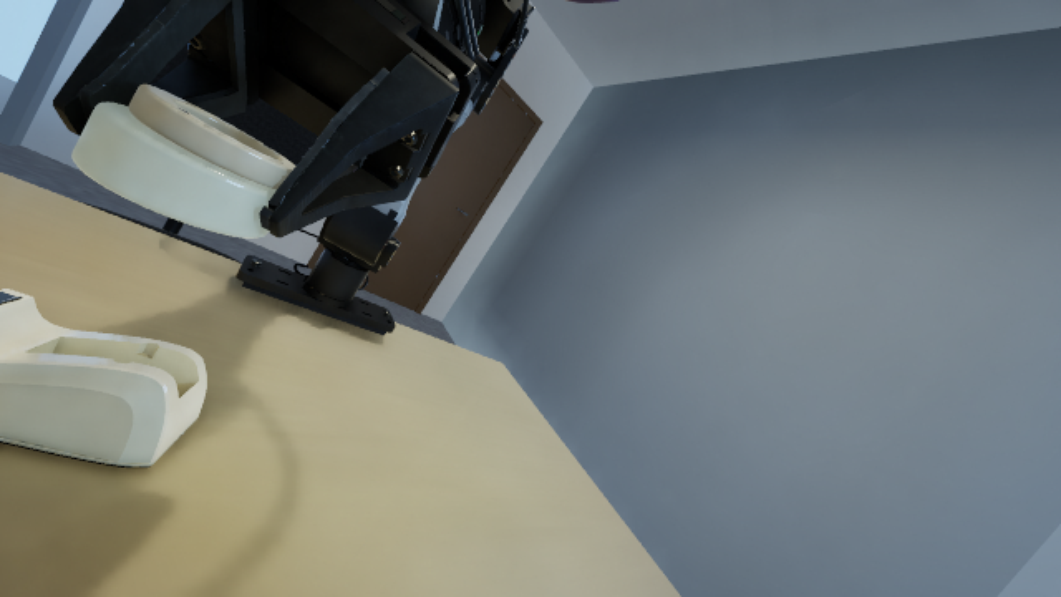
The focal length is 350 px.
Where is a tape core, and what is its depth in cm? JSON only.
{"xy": [237, 160], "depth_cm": 9.5}
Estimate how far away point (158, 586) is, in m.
0.17
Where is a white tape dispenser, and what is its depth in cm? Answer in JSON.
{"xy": [58, 382], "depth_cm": 18.1}
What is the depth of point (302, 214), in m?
0.12
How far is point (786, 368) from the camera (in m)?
1.36
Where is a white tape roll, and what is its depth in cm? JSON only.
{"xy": [227, 196], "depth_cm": 9.6}
